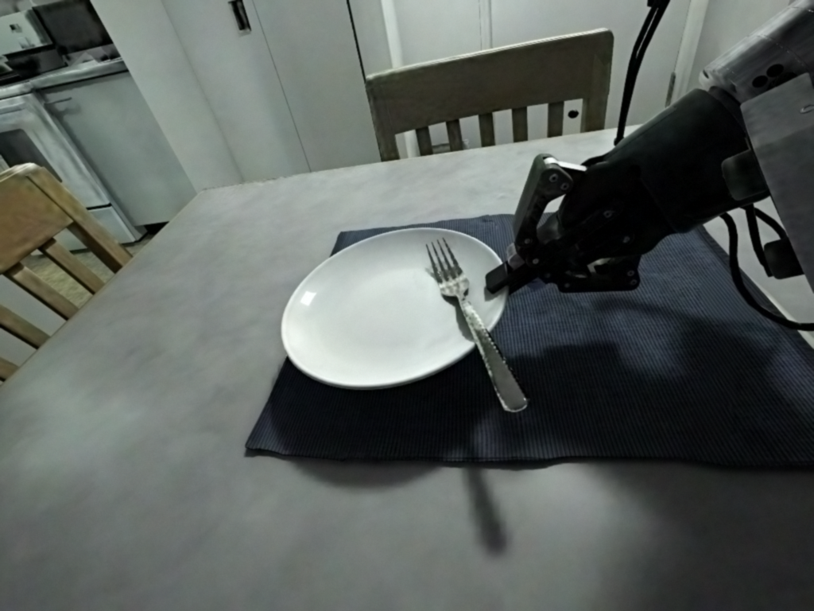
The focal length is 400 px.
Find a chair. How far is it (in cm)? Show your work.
Pixel: (397, 88)
Endpoints: (372, 120), (610, 77)
Size in pixels = sqrt((610 - 372)**2 + (120 - 77)**2) = 242 px
Real size ~ 42.1 cm
Distance from the camera = focal length * real size / size in pixels = 400 * 42.1 / 242 = 69.6 cm
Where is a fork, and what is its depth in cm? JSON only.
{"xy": [494, 360], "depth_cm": 25.5}
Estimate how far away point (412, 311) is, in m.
0.34
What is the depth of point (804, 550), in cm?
21.1
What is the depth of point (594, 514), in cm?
24.1
